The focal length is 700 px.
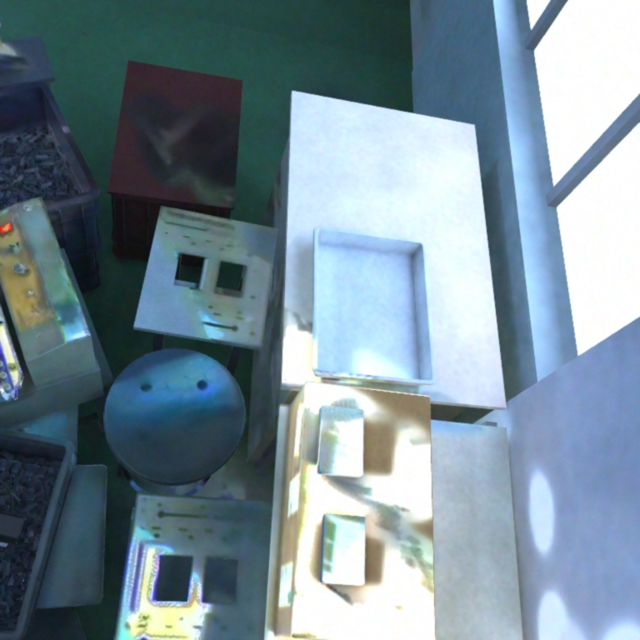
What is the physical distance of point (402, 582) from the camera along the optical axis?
4.424 ft

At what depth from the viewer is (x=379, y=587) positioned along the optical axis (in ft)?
4.380

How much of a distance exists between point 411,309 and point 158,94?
113.3 cm

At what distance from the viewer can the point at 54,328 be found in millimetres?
1428

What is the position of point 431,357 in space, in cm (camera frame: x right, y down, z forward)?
(26.7, 9.1, 167.3)

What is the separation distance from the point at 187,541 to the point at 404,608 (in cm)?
52.3

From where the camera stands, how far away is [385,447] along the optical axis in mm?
1452

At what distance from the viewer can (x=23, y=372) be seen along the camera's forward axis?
1543 millimetres

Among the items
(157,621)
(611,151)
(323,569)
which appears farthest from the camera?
(611,151)

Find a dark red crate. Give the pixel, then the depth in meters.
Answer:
(166,115), 2.225 meters

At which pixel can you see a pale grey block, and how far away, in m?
(341, 431), 1.414 m

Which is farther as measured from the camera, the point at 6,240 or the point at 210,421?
the point at 210,421

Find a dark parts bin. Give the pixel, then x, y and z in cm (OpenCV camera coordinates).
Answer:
[45, 445], at (-61.0, 27.9, 154.8)

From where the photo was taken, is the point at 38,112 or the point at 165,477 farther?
the point at 38,112

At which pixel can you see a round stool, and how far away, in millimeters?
(197, 404), 1708 millimeters

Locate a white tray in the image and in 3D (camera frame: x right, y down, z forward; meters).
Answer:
(359, 299), at (0.100, -0.051, 1.754)

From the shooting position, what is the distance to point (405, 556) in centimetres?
137.0

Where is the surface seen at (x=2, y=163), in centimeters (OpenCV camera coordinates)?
(-88.3, -43.5, 194.0)

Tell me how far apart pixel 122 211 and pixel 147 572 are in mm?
1130

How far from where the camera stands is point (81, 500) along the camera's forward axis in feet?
5.360

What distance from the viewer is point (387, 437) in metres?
1.461

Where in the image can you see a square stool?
(231, 315)

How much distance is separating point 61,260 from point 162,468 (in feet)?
1.723
